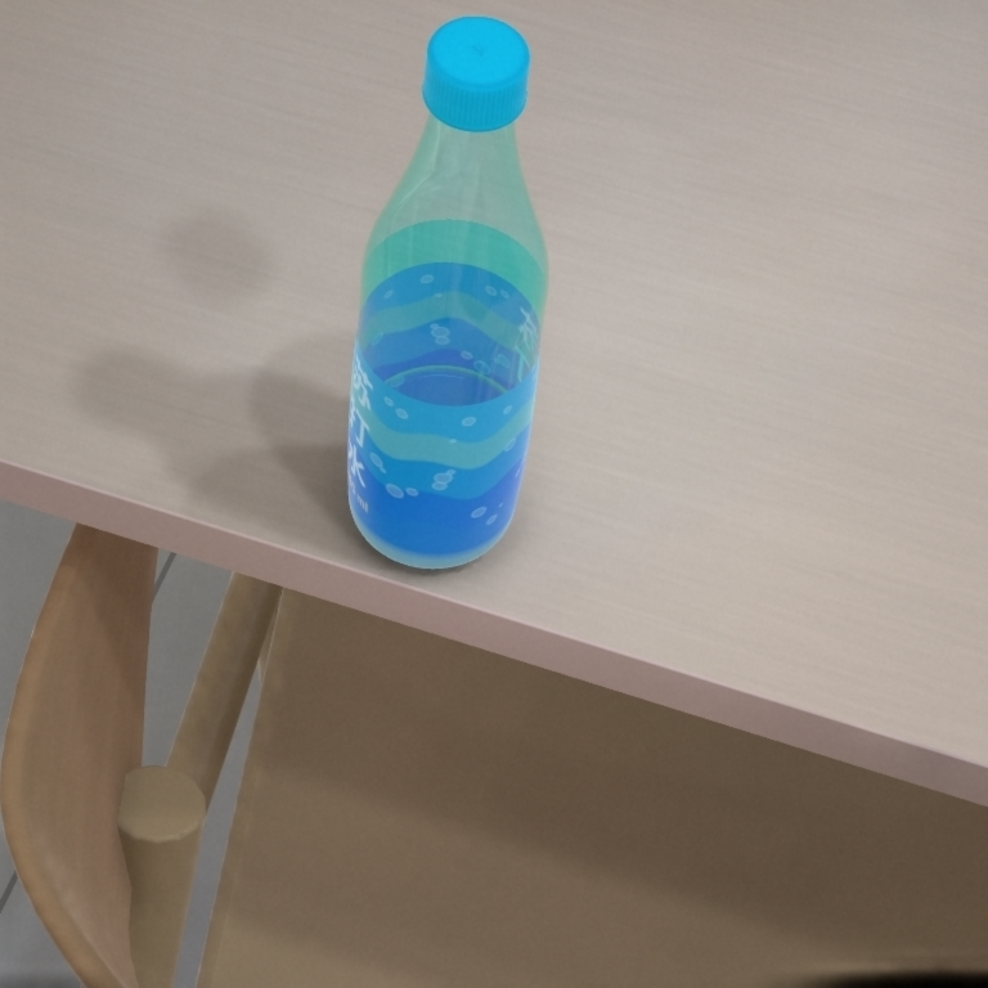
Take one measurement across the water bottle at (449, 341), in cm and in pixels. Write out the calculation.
True span ≈ 5.8 cm
Edges: (356, 332), (540, 351)
Span in the image = √((540 - 356)² + (351 - 332)²) = 185 px
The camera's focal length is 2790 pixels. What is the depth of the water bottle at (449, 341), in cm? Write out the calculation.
Distance = focal length · true span / span in the image = 2790 · 5.8 / 185 = 87.5 cm
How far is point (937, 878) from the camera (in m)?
1.253
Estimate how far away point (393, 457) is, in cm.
90.4
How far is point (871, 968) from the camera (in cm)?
122.5
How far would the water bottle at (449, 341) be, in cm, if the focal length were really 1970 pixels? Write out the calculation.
Distance = focal length · true span / span in the image = 1970 · 5.8 / 185 = 61.8 cm
